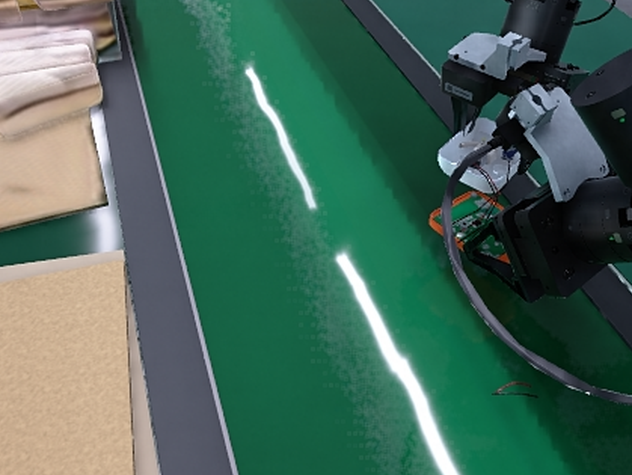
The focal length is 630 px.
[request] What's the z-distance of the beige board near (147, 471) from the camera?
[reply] 429 mm
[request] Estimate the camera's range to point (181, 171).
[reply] 653 mm
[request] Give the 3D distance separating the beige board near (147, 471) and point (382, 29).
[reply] 655 mm
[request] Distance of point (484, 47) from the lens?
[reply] 488 mm
